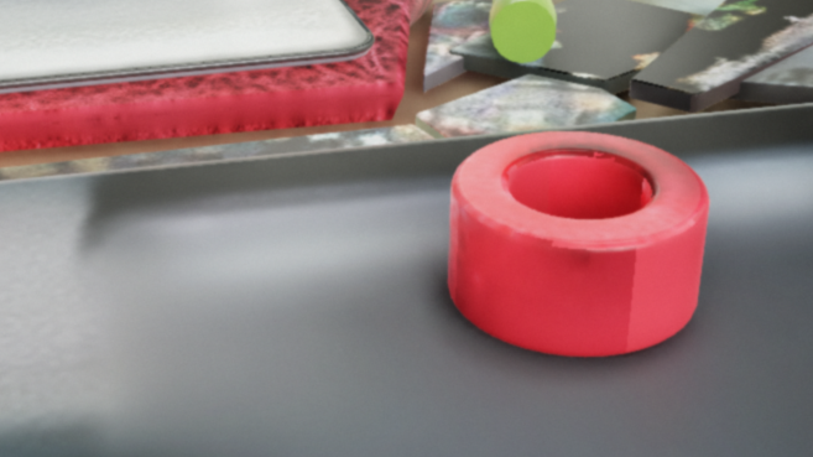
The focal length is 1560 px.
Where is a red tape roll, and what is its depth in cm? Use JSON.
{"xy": [551, 213], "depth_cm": 19.9}
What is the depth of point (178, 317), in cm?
19.0
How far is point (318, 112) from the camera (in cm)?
30.9
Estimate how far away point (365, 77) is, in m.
0.31
